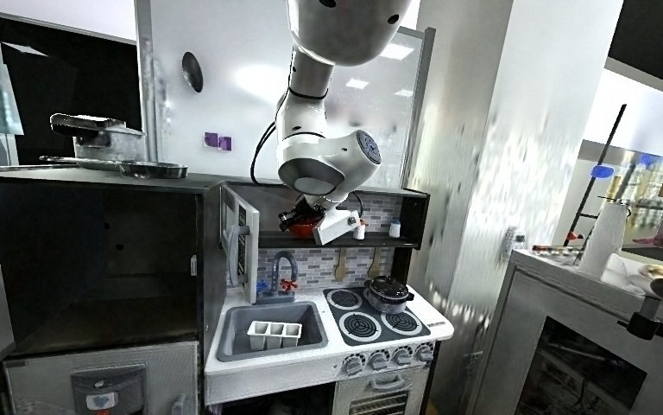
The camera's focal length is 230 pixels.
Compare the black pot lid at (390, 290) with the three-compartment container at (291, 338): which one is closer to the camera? The closer one is the three-compartment container.
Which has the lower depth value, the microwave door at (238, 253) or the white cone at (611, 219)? The microwave door is closer.
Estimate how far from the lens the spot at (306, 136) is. Estimated at 361 millimeters.
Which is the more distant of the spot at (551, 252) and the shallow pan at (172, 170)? That would be the spot at (551, 252).
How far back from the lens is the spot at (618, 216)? It's about 605 millimeters away.
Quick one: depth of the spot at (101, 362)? About 405 millimeters from the camera.
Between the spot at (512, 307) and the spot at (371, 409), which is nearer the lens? The spot at (371, 409), by the look of it.
